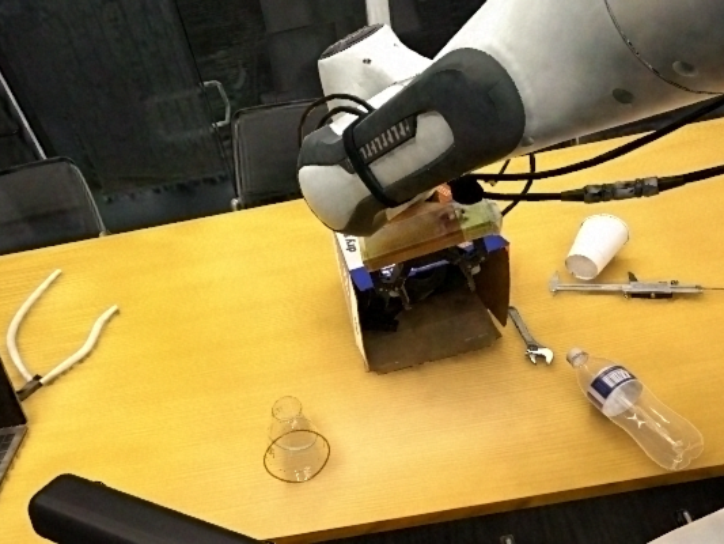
Can you tell how far the clear plastic bottle located at 624,396 is from the camera in inches? Estimated at 27.8 in.
Distance from camera to the silver wrench located at 538,352: does it exceed 43 in? Nope.
Do you think the spot at pixel 579,487 or the silver caliper located at 658,290 is closer to the camera? The nearer one is the spot at pixel 579,487.
how far away is the clear plastic cup located at 299,435 from the camera in this shot
I need it in inches. 31.4 in.
Please report the distance between the lens and the white paper cup located at 601,237. I need it in inches. Maybe 38.2 in.
What's farther from the viewpoint: the spot at pixel 427,312 or the spot at pixel 84,306? I think the spot at pixel 84,306.
The spot at pixel 643,473 is how far from the camera in inches? I'd estimate 26.9 in.
Is the gap between the camera and the spot at pixel 139,527 smaller than 6 in? Nope.
